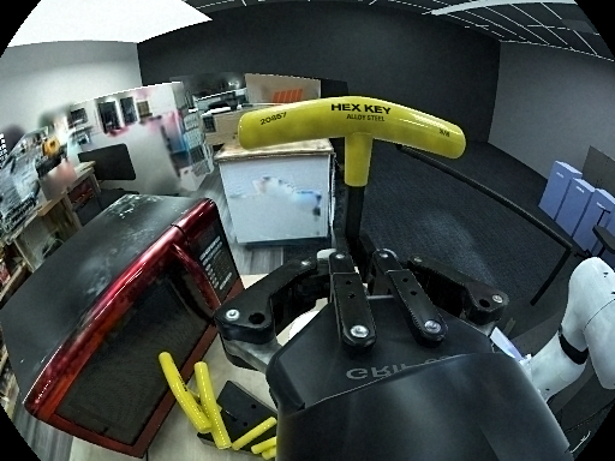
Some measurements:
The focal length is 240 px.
Operator: Compute the distance along the gripper's forward axis from the finger tips to the microwave at x=129, y=298. Use a full sentence.
Robot: In the pointing direction, the distance still to close between the jaws and the microwave at x=129, y=298 is 0.06 m.
Operator: Test item: indicate whether the microwave at x=129, y=298 is located left or right of the gripper. Use a full sentence.
Robot: Horizontally, the microwave at x=129, y=298 is offset from the gripper to the left.
Operator: What is the vertical displacement of the microwave at x=129, y=298 from the gripper axis in the gripper frame? Use a full sentence.
Robot: The gripper's vertical error to the microwave at x=129, y=298, expressed in its own frame, is 0.12 m down.
